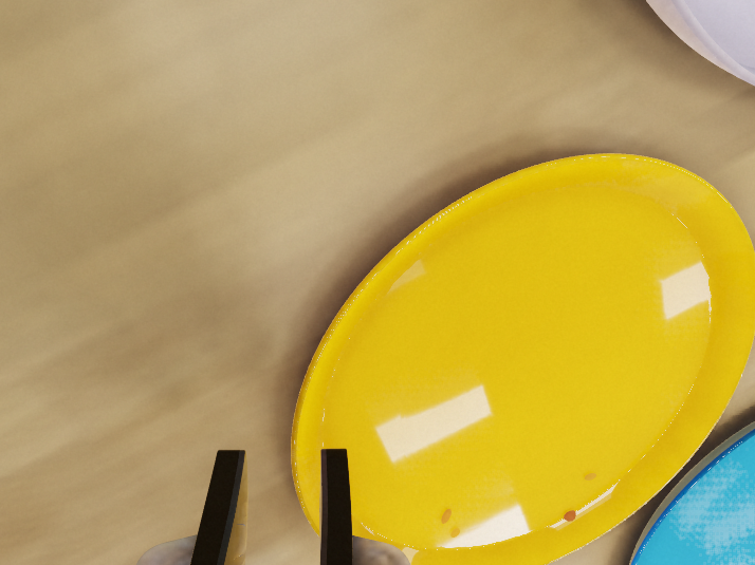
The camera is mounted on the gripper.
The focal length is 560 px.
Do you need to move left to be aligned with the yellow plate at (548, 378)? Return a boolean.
False

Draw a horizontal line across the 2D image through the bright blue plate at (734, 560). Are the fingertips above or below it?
Above

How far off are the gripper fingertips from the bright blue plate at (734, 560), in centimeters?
Around 29.1 cm

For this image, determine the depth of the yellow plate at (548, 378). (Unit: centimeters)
Around 20.0 cm

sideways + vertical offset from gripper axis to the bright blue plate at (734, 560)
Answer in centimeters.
22.9 cm right and 15.1 cm down

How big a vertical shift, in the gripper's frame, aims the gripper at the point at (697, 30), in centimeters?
10.7 cm up

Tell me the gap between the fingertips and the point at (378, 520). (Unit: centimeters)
Around 7.9 cm

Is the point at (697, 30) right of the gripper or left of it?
Right

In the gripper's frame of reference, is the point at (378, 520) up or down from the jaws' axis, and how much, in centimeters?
6.0 cm down

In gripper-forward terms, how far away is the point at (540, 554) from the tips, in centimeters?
Around 5.5 cm

